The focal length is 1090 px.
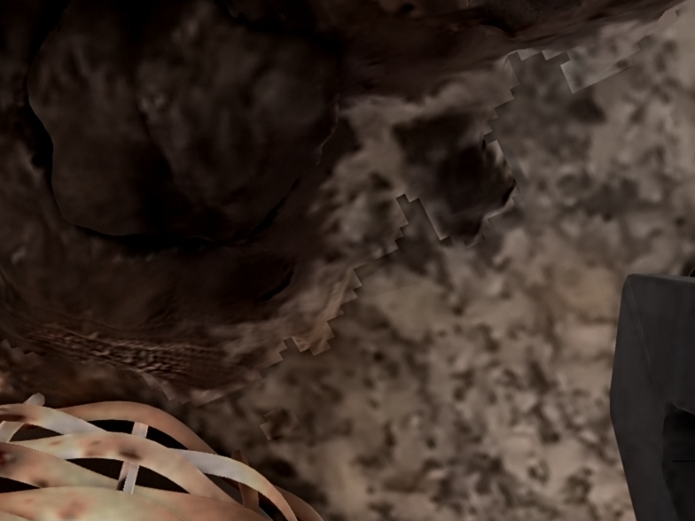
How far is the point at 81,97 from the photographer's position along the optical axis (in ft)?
0.615

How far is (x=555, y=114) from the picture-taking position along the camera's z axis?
224 millimetres

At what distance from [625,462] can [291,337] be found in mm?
146

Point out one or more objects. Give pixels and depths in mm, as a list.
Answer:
- soil clod (215, 146): 184 mm

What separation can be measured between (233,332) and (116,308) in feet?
0.116

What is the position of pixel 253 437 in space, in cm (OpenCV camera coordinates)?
(-2.2, 4.2, 25.6)

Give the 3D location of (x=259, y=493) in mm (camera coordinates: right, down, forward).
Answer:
(-20, 53, 247)

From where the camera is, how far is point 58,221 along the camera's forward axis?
200 mm

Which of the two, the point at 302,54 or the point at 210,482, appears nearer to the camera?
the point at 302,54

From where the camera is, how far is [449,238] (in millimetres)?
236

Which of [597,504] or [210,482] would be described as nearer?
[210,482]

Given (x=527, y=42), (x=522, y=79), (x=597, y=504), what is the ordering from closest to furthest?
(x=527, y=42), (x=522, y=79), (x=597, y=504)

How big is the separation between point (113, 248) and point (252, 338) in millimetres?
48

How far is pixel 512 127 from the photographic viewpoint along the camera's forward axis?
225 mm

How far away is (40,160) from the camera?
19.7 centimetres

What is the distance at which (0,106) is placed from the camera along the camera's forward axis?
191 millimetres

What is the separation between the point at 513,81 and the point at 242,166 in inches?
2.60

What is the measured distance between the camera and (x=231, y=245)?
0.681ft
